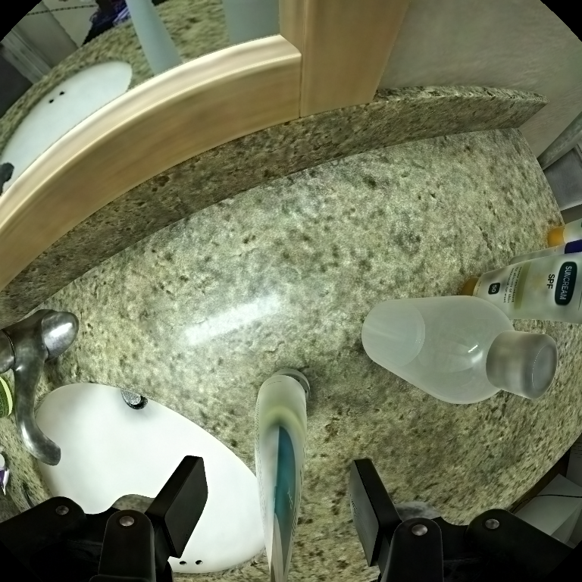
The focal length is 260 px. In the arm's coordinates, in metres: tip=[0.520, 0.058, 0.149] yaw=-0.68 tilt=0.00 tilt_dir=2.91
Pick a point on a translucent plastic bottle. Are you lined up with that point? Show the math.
Translucent plastic bottle: at (411, 330)
Spot straight below the gripper: (285, 387)
Gap right in the picture ~ 0.070 m
Gap up in the picture ~ 0.053 m
Picture right, in the arm's axes = (cos(yaw), sin(yaw)) = (cos(-0.68), sin(-0.68)) = (0.778, -0.629)
Picture up, in the arm's axes = (-sin(yaw), cos(yaw)) = (0.629, 0.778)
Move = gap right * picture right + gap up * picture up = 0.070 * (0.778, -0.629) + 0.053 * (0.629, 0.778) = (0.088, -0.003) m
Target = tip + move = (0.520, 0.058) + (0.088, -0.003) = (0.608, 0.055) m
Length of the move = sqrt(0.088**2 + (-0.003)**2) = 0.088 m
Lined up (within 0.02 m)? 0.088 >= 0.02, so no
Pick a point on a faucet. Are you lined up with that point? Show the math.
Faucet: at (35, 343)
Spot straight below the gripper: (285, 387)
Gap right in the picture ~ -0.280 m
Gap up in the picture ~ 0.019 m
Picture right, in the arm's axes = (cos(yaw), sin(yaw)) = (cos(-0.68), sin(-0.68)) = (0.778, -0.629)
Picture up, in the arm's axes = (-sin(yaw), cos(yaw)) = (0.629, 0.778)
Move = gap right * picture right + gap up * picture up = -0.280 * (0.778, -0.629) + 0.019 * (0.629, 0.778) = (-0.206, 0.191) m
Target = tip + move = (0.520, 0.058) + (-0.206, 0.191) = (0.314, 0.249) m
Length of the move = sqrt((-0.206)**2 + 0.191**2) = 0.281 m
Lined up (within 0.02 m)? 0.281 >= 0.02, so no
